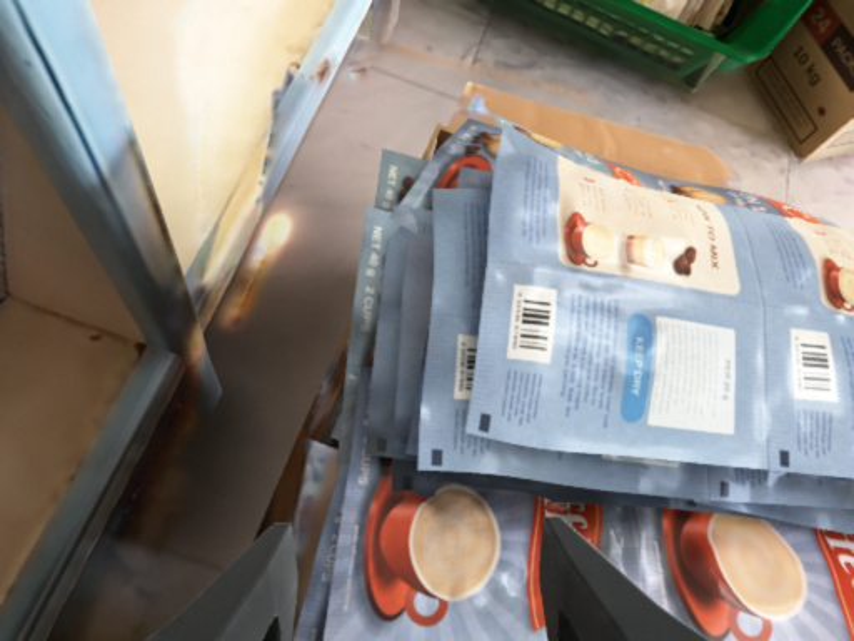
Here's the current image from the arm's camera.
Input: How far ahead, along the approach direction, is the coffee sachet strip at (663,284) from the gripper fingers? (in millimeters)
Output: 168 millimeters forward.
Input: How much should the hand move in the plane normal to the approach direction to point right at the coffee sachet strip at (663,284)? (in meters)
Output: You'd move 0.106 meters right and 0.016 meters down.
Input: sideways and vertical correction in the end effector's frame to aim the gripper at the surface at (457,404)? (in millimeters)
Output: Go 17 millimeters right and 52 millimeters down.
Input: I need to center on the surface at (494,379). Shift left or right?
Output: Should be right.
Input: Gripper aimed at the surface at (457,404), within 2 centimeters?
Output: No.
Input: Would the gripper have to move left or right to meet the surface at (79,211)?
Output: I'd say left.
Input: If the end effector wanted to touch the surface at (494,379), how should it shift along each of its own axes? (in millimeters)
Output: It's 31 millimeters right, 42 millimeters down and 134 millimeters forward in the gripper's frame.
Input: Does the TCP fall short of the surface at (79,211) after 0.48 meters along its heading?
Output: No.
